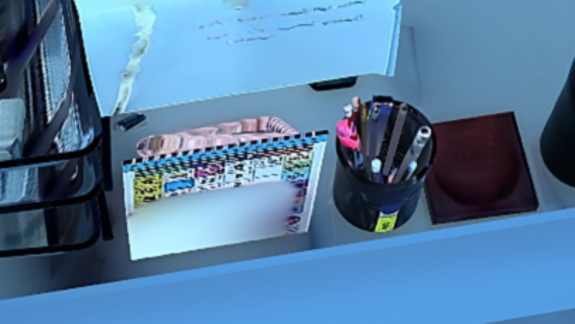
Report the point-to-point distance between the dark red-brown coaster near (496, 171) and the desk calendar near (211, 212).
Answer:
Roughly 286 millimeters.
Report the point-to-point distance between the point at (382, 217) and the point at (48, 205).
Answer:
Roughly 307 millimeters.
Report the point-to-point distance between the point at (219, 184) and the point at (175, 236).
Answer:
Roughly 114 millimeters.
Report the point-to-point distance between the point at (19, 160) and the point at (440, 159).
Answer:
Roughly 417 millimeters.
The dark red-brown coaster near (496, 171) vs the point at (19, 160), which is nearer the lens?
Answer:
The point at (19, 160) is closer to the camera.
Please tell me the depth of the point at (48, 205) as seen from the camera.
Answer:
That's 1085 millimeters.
